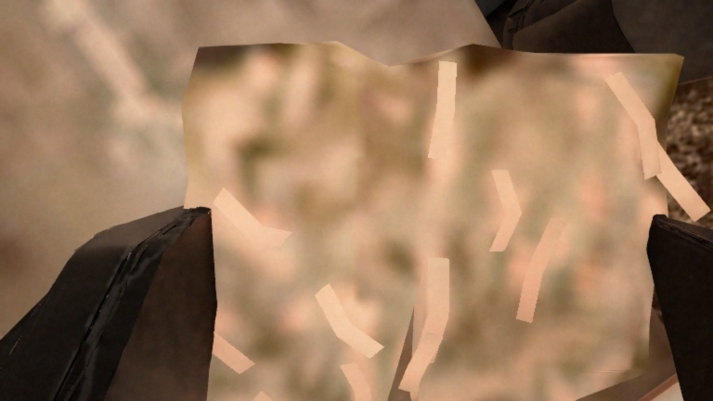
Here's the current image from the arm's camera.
Prompt: Tell me how far into the scene point (316, 215) sits, measured from the camera. Report lengths in centimeters.
Response: Relative to the camera, point (316, 215) sits at a depth of 9.7 centimetres.

Prompt: distance point (210, 178) and point (628, 305)
Report lengths in centimeters.
Response: In the real scene, point (210, 178) and point (628, 305) are separated by 6.7 centimetres, point to point.

Prompt: Is point (228, 183) at less than 5 centimetres from the camera? Reply YES or NO.
Response: NO.

Prompt: Tell me how far into the scene point (210, 178) sits, measured from the camera. Report lengths in centimeters.
Response: The camera is separated from point (210, 178) by 9.6 centimetres.

Prompt: From this vantage point, how far off is point (537, 202) in centimeters?
Response: The distance between the lens and point (537, 202) is 9.6 centimetres.

